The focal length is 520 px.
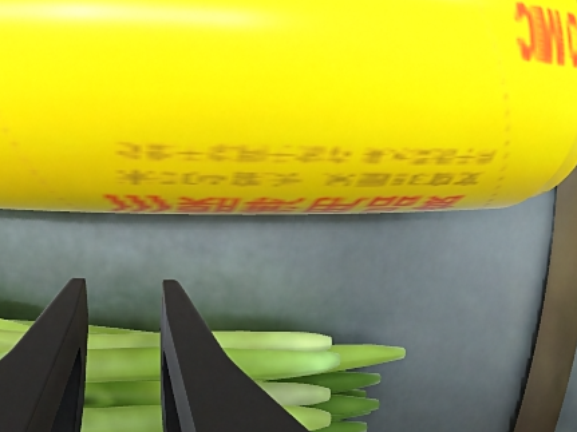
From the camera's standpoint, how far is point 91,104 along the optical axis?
0.092 m

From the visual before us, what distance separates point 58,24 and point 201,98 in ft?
0.102

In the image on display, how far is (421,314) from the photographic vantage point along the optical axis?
0.710 ft

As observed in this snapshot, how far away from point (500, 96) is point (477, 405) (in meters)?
0.170

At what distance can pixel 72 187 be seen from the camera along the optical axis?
107 millimetres

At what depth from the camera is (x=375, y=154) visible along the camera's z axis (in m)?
0.116

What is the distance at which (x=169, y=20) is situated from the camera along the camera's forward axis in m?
0.090

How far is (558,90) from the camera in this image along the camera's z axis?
12.1 cm

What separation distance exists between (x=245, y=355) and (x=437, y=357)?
0.362 ft

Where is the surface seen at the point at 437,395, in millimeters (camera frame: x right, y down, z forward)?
(71, 81, 224)

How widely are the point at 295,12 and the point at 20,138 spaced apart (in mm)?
61

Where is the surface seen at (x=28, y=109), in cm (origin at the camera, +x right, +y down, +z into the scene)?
(-5.0, -2.0, 8.9)

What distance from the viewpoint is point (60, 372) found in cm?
7.1

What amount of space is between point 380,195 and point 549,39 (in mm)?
60

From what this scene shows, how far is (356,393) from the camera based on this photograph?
0.192m

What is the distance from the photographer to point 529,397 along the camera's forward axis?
0.235m

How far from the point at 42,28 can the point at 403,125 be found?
0.257 ft

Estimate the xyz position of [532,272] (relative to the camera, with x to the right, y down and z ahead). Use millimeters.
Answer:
(119, 30, 234)
